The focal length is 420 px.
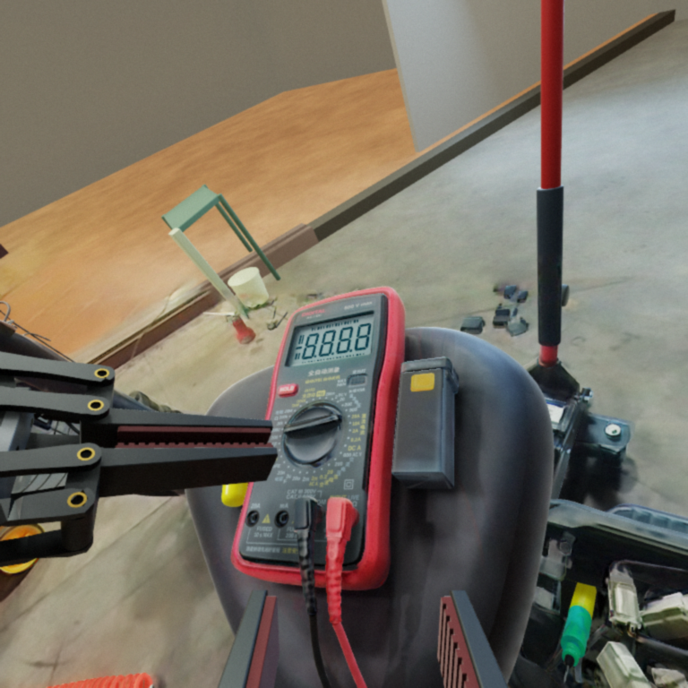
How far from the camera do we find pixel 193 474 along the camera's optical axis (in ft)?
0.633

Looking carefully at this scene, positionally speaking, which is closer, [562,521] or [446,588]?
[446,588]

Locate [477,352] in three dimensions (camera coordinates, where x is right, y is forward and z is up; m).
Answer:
(0.086, 0.272, -0.005)

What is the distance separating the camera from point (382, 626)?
201 mm

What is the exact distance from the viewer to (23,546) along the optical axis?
0.160 metres

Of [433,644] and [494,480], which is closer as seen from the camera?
[433,644]

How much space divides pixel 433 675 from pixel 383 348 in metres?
0.164

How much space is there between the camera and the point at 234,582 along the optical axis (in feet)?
0.821

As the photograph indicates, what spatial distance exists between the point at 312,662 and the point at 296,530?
67mm

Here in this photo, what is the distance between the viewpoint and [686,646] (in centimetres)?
31.0

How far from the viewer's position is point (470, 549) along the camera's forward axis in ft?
0.666

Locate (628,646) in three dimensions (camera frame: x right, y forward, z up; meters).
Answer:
(0.242, 0.359, -0.257)

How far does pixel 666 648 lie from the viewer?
0.969 feet

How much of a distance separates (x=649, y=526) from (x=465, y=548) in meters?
0.240

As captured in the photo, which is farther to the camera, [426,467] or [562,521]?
[562,521]

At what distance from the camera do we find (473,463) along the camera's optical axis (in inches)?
8.85

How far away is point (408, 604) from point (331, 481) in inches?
2.66
